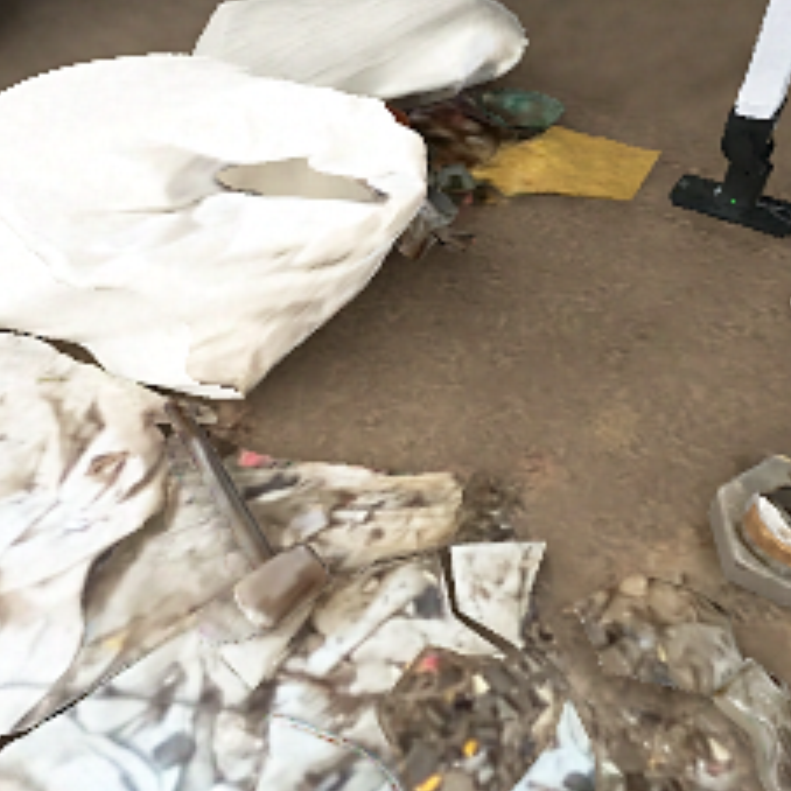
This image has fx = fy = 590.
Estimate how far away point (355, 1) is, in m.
0.98
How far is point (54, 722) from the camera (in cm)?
58.4
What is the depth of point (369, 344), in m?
0.85
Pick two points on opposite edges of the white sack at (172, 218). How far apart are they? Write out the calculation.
Physical size ≈ 47.8 cm
Edge pixels: (132, 380), (212, 60)
Apparent size = √((212 - 132)² + (380 - 60)²) = 330 px
